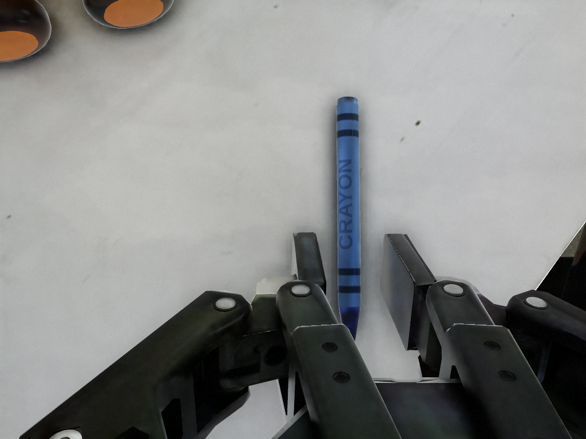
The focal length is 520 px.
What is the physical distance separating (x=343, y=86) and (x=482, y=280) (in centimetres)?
8.7

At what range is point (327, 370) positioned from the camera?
0.091 m

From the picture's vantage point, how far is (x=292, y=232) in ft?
0.602

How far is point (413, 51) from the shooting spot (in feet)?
0.631

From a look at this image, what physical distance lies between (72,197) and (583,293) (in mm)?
459

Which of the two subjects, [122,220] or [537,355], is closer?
[537,355]

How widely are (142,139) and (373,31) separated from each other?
3.67 inches

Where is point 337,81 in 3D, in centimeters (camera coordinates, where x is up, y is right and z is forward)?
(5.1, 1.6, 18.9)

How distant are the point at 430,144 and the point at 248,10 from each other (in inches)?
3.27

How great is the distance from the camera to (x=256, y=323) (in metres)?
0.122

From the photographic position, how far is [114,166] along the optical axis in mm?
180

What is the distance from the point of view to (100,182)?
0.179 m

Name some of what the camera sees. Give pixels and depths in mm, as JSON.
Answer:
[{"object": "blue crayon", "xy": [345, 247], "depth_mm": 176}]

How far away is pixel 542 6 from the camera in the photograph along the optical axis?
19.8 cm

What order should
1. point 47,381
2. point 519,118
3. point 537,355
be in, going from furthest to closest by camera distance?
point 519,118 → point 47,381 → point 537,355

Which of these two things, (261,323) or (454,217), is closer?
(261,323)

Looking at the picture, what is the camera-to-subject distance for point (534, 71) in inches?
7.70

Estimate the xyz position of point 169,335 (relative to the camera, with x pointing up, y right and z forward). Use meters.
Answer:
(-0.024, -0.026, 0.107)
